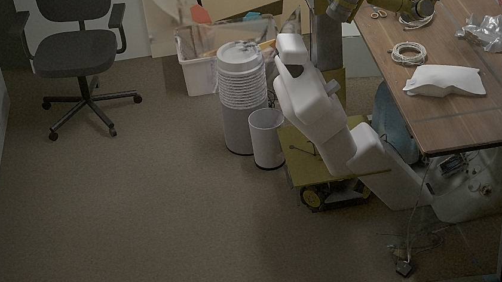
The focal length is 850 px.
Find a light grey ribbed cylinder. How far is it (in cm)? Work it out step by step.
Location: (238, 85)
Endpoints: (238, 40), (248, 155)
Size in pixels = √((248 − 238)² + (155 − 40)²) = 115 px
Real size ≈ 66.7 cm
Depth = focal length × real size / size in pixels = 850 × 66.7 / 115 = 493.0 cm
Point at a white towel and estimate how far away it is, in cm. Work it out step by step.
Location: (465, 77)
Endpoints: (409, 79), (482, 83)
Size in pixels = √((482 − 409)² + (83 − 79)²) = 73 px
Real size ≈ 31.5 cm
Depth = focal length × real size / size in pixels = 850 × 31.5 / 73 = 366.8 cm
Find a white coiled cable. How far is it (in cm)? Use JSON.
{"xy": [420, 59], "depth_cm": 393.6}
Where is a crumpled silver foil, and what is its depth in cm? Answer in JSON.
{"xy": [484, 34], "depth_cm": 406.3}
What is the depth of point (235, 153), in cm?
492.0
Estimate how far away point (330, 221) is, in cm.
439.6
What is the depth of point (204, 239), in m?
4.361
